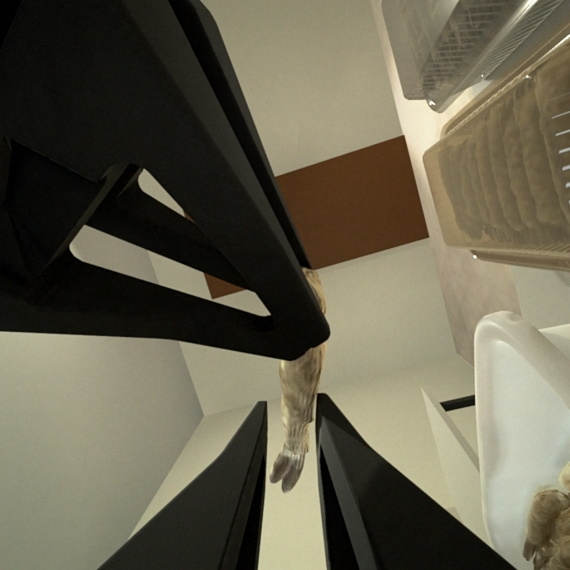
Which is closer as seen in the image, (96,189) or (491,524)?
(96,189)

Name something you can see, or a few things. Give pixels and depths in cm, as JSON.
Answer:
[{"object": "shrimp", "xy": [295, 388], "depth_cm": 10.3}]

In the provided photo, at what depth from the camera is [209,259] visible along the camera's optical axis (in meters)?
0.108

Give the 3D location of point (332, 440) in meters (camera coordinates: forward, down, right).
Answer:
(0.075, 0.034, 0.010)

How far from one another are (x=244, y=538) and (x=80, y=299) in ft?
0.224

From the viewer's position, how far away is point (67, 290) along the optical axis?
6.9 centimetres

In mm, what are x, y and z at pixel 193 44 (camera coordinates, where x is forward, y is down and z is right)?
(77, -53, -20)

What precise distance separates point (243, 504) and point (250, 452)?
0.013 metres

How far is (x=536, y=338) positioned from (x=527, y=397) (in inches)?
4.24

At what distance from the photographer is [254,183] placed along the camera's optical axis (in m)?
0.062

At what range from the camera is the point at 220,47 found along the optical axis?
0.084m

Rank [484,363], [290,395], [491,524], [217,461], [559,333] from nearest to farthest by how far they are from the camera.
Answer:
1. [217,461]
2. [290,395]
3. [559,333]
4. [484,363]
5. [491,524]

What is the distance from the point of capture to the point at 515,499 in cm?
31.4

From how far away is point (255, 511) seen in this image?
89 millimetres

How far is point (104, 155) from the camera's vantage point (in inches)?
1.79

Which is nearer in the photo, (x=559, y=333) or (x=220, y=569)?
(x=220, y=569)

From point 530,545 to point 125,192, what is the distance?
0.439m

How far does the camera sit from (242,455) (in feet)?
0.242
